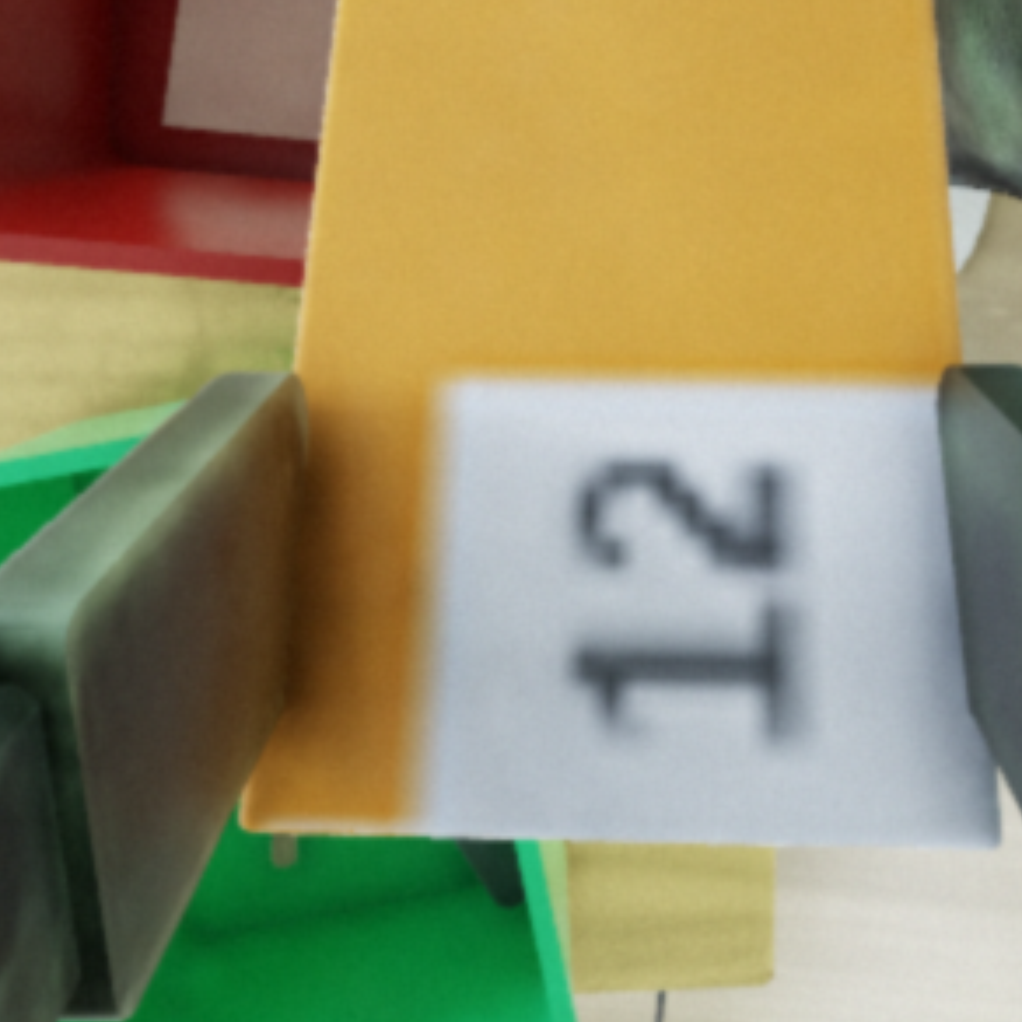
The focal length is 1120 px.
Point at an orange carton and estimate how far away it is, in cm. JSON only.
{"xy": [652, 173], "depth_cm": 9.1}
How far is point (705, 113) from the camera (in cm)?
9.3
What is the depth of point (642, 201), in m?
0.090
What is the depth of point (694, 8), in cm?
9.6
